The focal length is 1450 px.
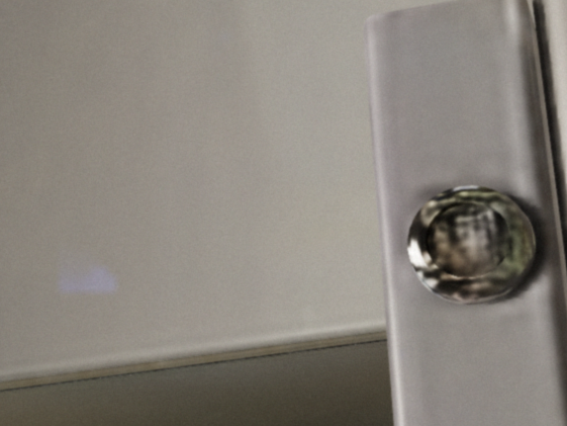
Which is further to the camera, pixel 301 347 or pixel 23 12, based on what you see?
pixel 23 12

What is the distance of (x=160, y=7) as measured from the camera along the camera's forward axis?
89.0cm

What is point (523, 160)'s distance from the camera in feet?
0.819

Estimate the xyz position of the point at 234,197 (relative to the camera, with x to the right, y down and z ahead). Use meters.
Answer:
(-0.028, -0.009, 0.835)

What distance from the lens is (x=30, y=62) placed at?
35.56 inches

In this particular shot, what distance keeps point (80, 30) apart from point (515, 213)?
0.687 meters

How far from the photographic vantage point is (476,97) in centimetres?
25.6

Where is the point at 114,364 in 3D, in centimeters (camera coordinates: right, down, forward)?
(-9.5, 8.5, 82.2)

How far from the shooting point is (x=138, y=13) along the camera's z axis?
89.3 centimetres

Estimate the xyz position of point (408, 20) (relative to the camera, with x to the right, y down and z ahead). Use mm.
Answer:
(23, -35, 265)

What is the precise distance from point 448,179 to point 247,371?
60.7 centimetres

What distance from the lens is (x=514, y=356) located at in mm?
239

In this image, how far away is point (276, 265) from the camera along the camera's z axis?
2.672 feet

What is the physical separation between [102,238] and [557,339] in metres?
0.631

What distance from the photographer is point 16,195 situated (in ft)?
2.872

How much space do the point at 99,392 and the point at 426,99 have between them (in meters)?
0.643

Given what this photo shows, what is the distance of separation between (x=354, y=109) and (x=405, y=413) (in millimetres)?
599

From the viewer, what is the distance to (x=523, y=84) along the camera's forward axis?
254 mm

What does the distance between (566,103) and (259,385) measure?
2.111ft
